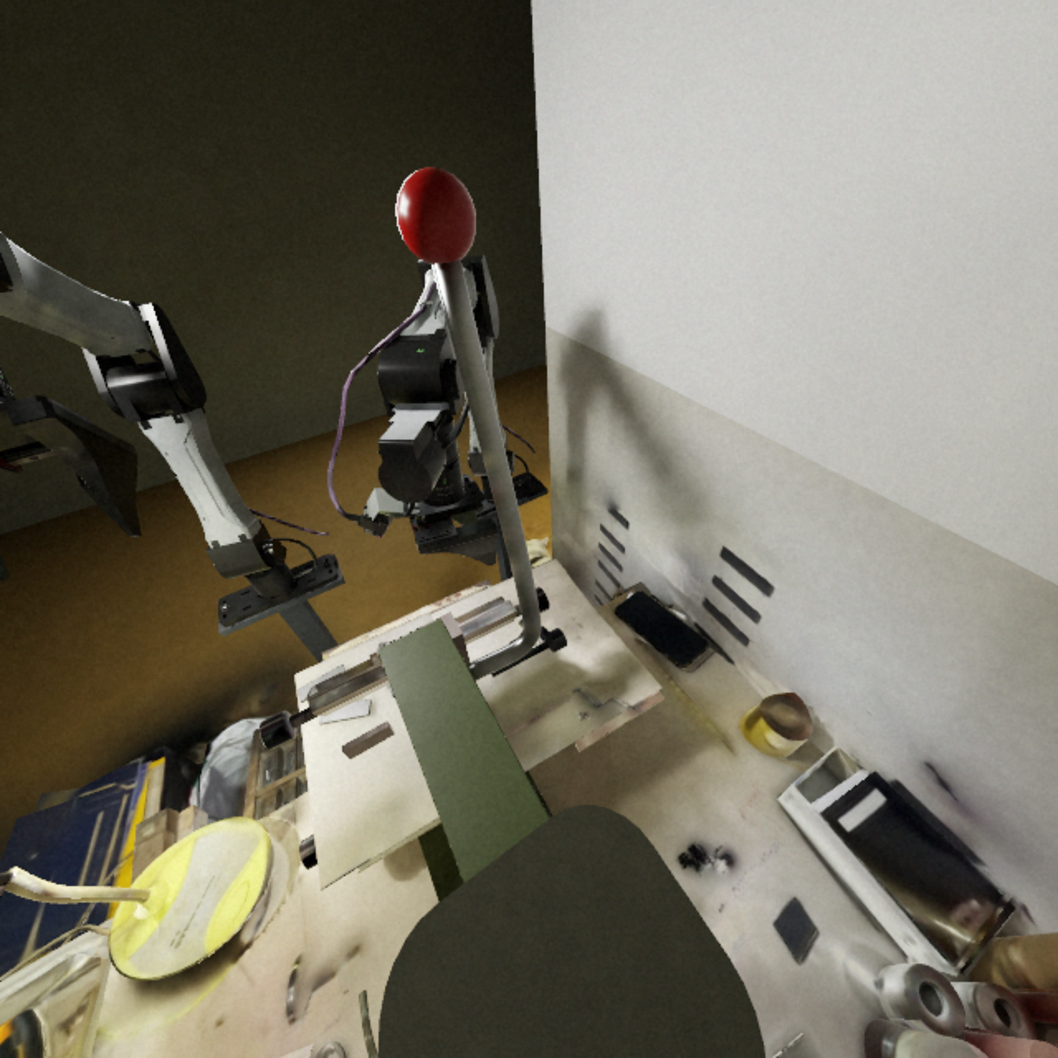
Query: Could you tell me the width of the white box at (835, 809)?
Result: 12.3 centimeters
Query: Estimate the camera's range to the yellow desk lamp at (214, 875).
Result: 54.6 centimeters
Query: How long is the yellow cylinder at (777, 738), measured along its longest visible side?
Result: 10.0 centimeters
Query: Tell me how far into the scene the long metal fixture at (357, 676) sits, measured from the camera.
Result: 47.4 centimeters
